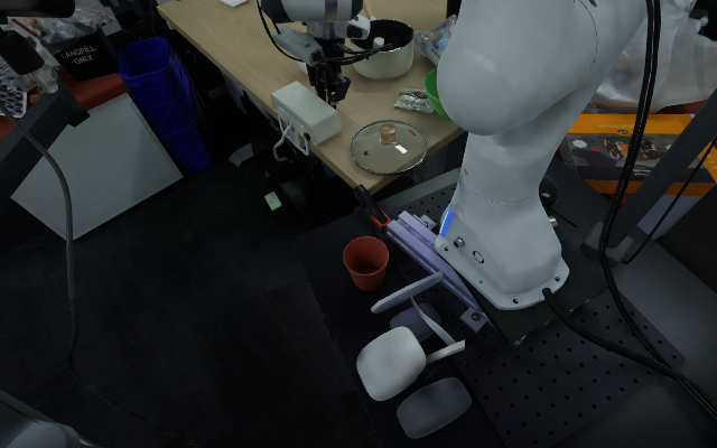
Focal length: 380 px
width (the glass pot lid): 6.7 in
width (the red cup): 2.9 in
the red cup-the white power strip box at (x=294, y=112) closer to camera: The red cup
